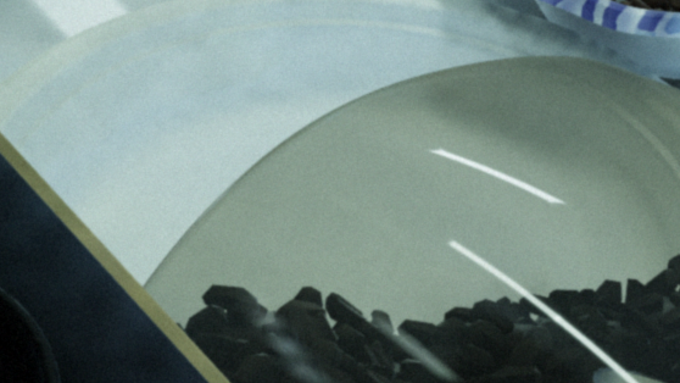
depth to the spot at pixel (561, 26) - 32.5 inches
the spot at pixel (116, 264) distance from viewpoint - 17.4 inches
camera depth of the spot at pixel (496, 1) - 34.4 inches
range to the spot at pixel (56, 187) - 30.7 inches
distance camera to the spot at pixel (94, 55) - 31.6 inches
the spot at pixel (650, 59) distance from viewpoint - 32.5 inches
